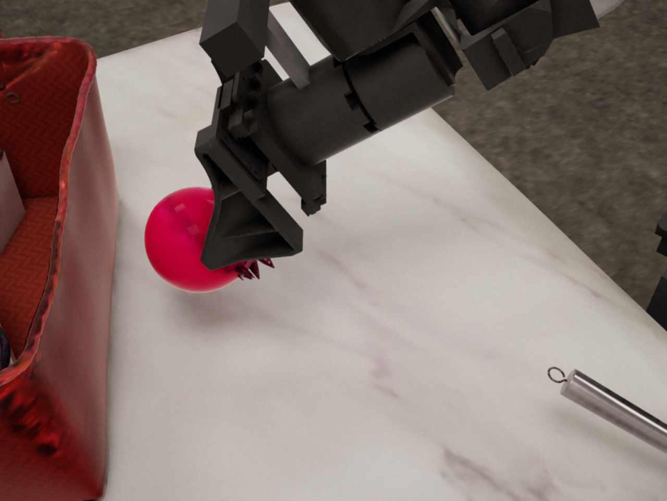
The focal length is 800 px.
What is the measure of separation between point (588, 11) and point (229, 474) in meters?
0.393

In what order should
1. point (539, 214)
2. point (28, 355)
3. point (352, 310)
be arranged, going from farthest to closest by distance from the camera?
point (539, 214)
point (352, 310)
point (28, 355)

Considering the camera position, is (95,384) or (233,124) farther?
(95,384)

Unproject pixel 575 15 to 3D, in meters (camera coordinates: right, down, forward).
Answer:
(0.137, -0.133, 0.453)

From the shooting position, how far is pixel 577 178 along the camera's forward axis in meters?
1.956

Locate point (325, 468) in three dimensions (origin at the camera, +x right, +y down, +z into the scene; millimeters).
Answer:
(-6, 160, 589)

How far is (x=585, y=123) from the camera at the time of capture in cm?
211.6

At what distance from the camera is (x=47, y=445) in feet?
1.642

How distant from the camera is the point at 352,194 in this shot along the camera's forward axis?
0.806 meters

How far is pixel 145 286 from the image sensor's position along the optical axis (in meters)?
0.714

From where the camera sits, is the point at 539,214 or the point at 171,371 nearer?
the point at 171,371

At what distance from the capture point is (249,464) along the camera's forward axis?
0.590 metres

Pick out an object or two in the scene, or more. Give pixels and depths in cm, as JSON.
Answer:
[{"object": "silver metal scoop", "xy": [641, 421], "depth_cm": 54.1}]

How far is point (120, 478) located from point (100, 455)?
0.086 ft

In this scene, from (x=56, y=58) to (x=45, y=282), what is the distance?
0.637 feet

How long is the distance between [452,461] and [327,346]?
141 mm

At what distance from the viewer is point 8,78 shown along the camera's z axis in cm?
69.4

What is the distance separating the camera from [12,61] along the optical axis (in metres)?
0.685
